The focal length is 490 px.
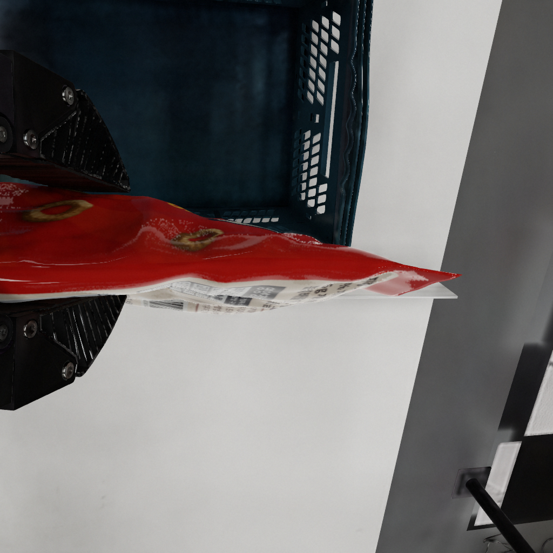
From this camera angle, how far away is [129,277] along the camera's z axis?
11.5 cm

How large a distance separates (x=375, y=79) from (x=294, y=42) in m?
0.091

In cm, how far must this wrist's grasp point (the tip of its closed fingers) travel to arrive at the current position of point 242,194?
31.3

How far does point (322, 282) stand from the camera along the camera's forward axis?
0.130 meters

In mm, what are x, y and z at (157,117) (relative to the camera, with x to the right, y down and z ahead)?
(-110, -147, 450)

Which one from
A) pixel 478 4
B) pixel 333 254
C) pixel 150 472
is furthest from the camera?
pixel 150 472

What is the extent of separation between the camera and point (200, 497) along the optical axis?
2.067 feet

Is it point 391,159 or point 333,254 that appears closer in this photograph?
point 333,254

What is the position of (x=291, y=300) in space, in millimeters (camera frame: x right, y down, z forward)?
(5, 7, 149)

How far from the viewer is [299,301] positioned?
15.3 centimetres

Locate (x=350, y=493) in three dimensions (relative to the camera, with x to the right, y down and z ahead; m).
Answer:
(0.104, 0.307, 0.687)

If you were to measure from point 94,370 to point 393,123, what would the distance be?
415 mm

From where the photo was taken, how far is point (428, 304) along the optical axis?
1.962 feet

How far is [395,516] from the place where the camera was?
1.841 meters

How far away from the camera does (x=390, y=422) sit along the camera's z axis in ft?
2.146

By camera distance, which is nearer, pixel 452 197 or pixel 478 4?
pixel 478 4

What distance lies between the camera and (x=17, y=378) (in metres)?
0.123

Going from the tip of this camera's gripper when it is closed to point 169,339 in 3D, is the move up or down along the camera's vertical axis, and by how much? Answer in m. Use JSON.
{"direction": "down", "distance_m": 0.085}

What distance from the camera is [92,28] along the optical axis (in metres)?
0.414

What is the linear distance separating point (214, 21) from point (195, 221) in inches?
14.10

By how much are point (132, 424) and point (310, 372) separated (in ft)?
0.717

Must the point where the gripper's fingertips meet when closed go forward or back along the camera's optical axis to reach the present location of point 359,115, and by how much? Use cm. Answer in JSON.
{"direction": "forward", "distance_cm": 13.5}

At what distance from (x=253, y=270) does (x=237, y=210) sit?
0.375 meters

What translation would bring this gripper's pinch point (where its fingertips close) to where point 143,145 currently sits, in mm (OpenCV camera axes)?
(-55, -107, 266)

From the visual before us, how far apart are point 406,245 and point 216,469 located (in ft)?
1.201

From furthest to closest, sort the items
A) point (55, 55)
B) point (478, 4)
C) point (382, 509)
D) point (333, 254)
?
point (382, 509), point (478, 4), point (55, 55), point (333, 254)
